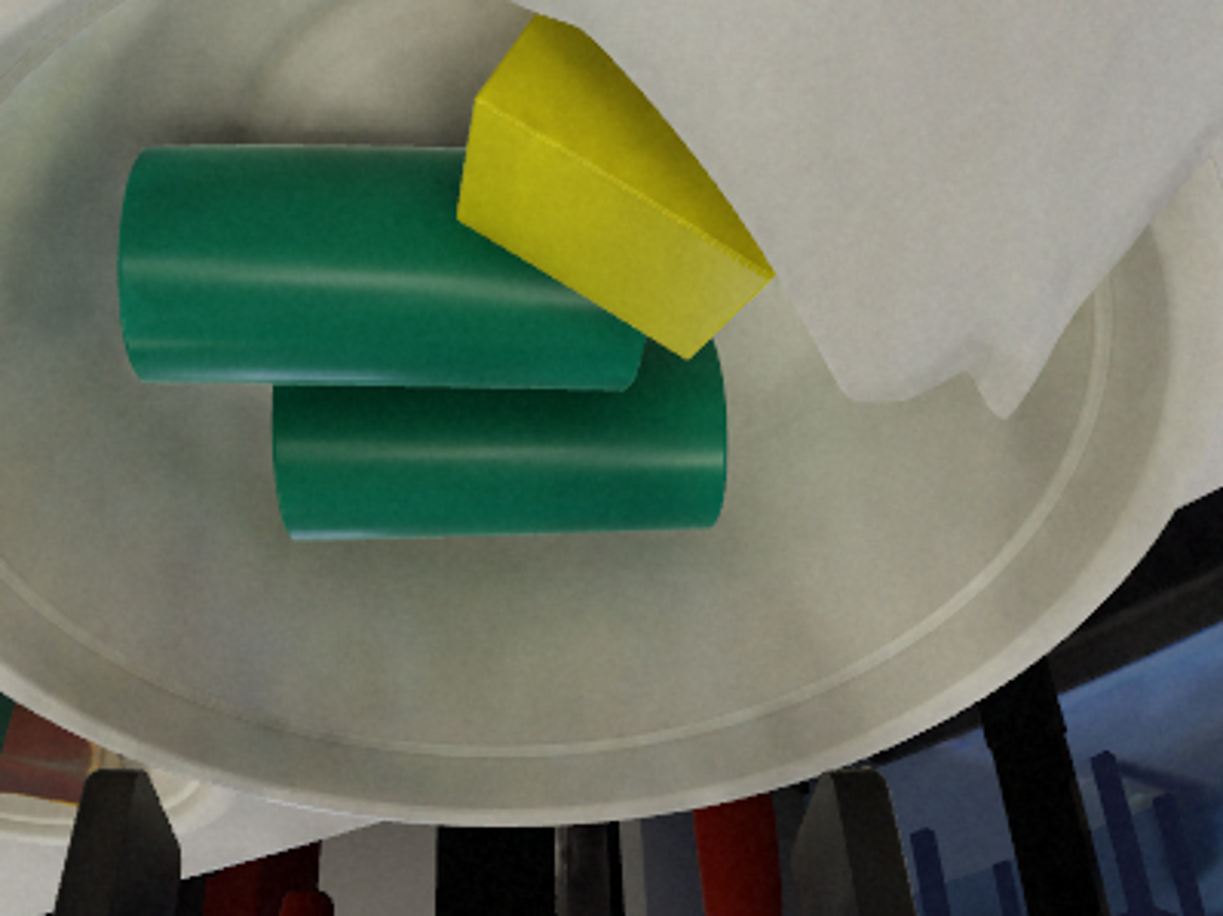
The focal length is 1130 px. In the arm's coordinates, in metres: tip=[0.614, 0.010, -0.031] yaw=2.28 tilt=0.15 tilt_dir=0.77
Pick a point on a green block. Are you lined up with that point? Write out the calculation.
Green block: pixel (295, 277)
Going straight down, the gripper lands at: (483, 508)
Error right in the image ~ -0.019 m
Error up in the image ~ 0.039 m
Image right, in the arm's axes = (cos(yaw), sin(yaw)) = (cos(2.28), sin(2.28)) = (-0.651, 0.759)
Image up, in the arm's axes = (-sin(yaw), cos(yaw)) = (-0.759, -0.651)
Move = error right * image right + error up * image up = -0.019 * (-0.651, 0.759) + 0.039 * (-0.759, -0.651) = (-0.017, -0.040) m
Target = tip + move = (0.614, 0.010) + (-0.017, -0.040) = (0.597, -0.030) m
Length of the move = sqrt((-0.017)**2 + (-0.040)**2) = 0.043 m
Lined up (within 0.02 m)? 0.043 >= 0.02, so no
